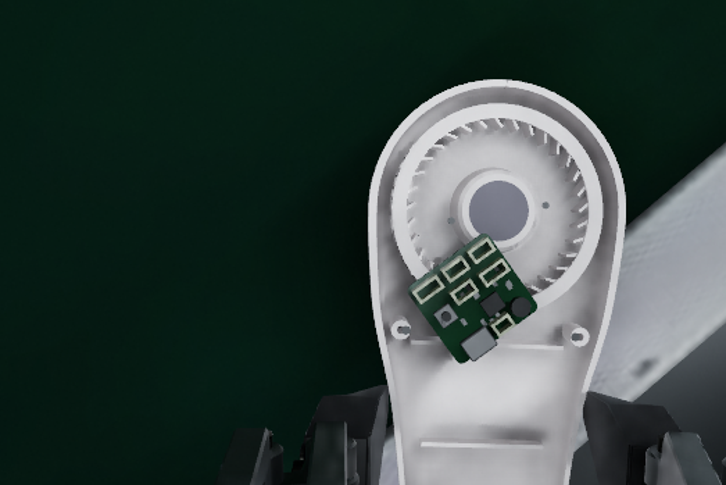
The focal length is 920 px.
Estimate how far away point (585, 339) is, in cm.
22.7
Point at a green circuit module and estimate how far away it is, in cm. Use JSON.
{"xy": [465, 296], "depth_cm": 21.7}
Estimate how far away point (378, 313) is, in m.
0.220
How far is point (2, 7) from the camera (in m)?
0.274
